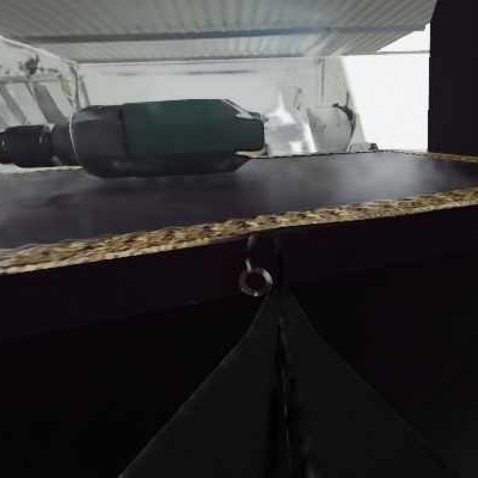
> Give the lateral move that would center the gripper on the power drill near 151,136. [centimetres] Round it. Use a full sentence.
Relative to the jaws, the side-to-side position of the power drill near 151,136 is 11 centimetres left.
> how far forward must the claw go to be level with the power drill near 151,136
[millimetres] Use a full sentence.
Moving straight along its axis, the tool tip reaches the level of the power drill near 151,136 after 171 millimetres.
